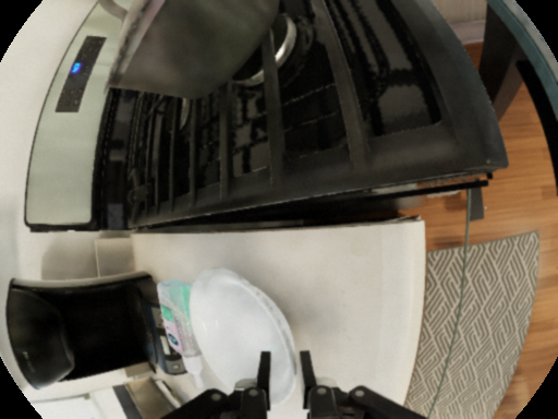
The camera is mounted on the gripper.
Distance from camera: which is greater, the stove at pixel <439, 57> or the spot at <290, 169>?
the spot at <290, 169>
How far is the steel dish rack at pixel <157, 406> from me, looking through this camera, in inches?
11.0in
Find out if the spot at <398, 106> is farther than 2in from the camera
yep
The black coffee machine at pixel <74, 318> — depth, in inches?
10.7in
